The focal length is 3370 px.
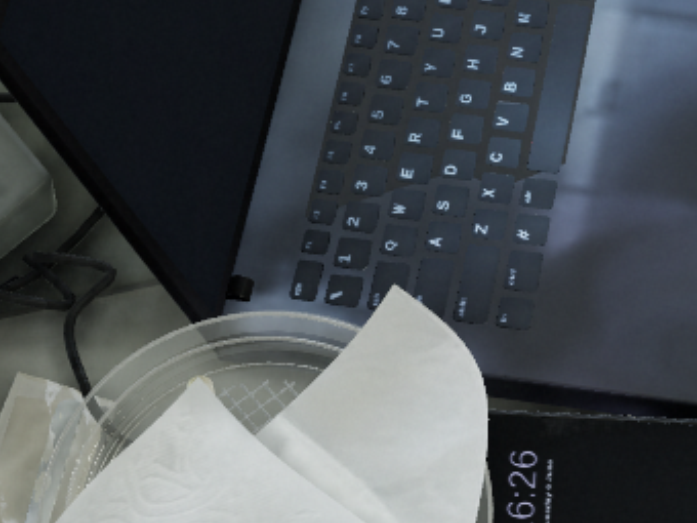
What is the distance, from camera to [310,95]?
1.494m

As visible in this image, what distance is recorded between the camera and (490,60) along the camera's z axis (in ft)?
4.923

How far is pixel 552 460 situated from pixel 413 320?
0.084 m

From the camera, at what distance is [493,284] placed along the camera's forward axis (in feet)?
4.717

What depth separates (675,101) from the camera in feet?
4.876

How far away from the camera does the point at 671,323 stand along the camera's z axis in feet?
4.673

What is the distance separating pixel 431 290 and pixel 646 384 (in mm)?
102

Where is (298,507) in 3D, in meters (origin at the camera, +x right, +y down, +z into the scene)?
(-0.020, 0.098, 1.352)

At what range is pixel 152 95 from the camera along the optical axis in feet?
4.559

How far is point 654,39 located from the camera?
150.4 cm

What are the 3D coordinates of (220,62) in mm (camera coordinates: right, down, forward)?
(-55, -85, 1446)

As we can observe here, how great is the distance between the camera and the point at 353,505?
1.370 meters

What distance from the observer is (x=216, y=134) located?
1.438m

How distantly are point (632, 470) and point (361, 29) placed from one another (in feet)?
0.826

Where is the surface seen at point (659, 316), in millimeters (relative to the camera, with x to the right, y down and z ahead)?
(132, 24, 1426)

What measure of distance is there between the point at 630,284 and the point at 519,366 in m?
0.063
